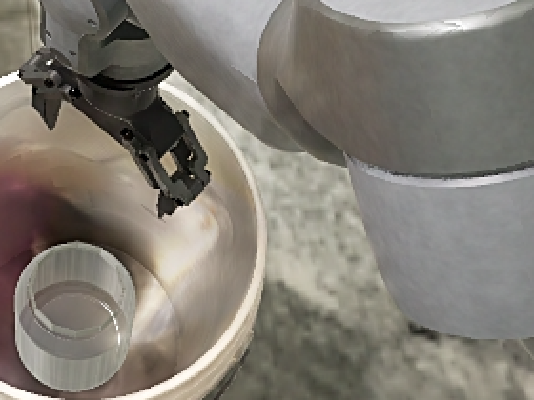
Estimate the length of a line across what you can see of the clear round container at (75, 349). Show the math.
True span ≈ 9.0 cm
Edges: (15, 317), (135, 317)
Apparent span = 135 − 15 = 120 px
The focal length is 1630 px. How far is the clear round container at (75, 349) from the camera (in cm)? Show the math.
Depth = focal length × true span / apparent span = 1630 × 9.0 / 120 = 122.2 cm
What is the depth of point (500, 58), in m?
0.452
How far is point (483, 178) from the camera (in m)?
0.464
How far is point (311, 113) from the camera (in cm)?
51.8
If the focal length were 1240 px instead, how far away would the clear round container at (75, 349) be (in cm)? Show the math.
Depth = focal length × true span / apparent span = 1240 × 9.0 / 120 = 93.0 cm
